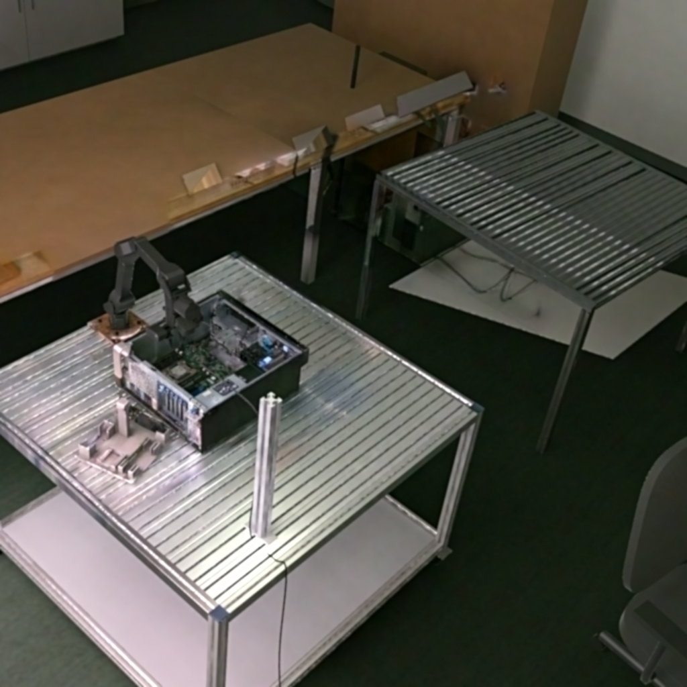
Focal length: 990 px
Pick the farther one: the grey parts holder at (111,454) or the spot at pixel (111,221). spot at pixel (111,221)
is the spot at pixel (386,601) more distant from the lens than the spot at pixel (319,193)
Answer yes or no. no
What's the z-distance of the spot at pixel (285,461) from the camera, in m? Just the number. 3.04
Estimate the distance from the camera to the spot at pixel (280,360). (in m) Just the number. 3.17
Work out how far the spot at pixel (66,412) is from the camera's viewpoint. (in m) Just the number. 3.10
